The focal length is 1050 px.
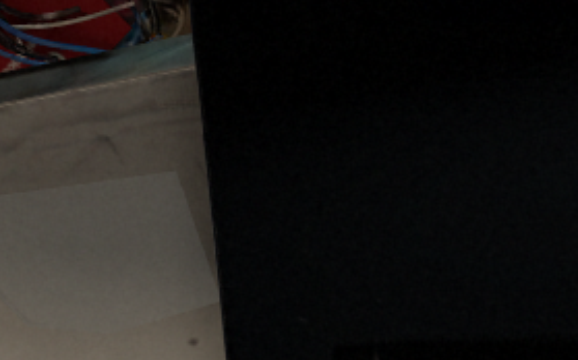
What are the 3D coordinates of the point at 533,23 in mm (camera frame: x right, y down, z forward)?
(39, -25, 163)

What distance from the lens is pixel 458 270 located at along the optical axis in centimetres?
18.7

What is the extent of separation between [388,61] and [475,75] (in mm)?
14

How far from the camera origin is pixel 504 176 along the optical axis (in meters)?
0.177

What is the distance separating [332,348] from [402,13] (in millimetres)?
68

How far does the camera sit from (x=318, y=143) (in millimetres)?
178

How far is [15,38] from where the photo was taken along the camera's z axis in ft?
2.918

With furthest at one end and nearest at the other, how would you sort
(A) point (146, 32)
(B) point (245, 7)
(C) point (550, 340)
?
1. (A) point (146, 32)
2. (C) point (550, 340)
3. (B) point (245, 7)

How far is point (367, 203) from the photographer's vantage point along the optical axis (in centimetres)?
18.2

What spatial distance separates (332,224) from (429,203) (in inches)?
0.70

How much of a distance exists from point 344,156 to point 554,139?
35 millimetres

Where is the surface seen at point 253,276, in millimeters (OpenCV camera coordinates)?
(-6, 17, 193)

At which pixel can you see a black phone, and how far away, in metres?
(473,203), 0.180 metres

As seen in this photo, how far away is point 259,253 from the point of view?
0.624 feet

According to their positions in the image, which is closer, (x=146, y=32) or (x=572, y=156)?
(x=572, y=156)

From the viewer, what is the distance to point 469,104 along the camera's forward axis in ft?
0.560

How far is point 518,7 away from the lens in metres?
0.162
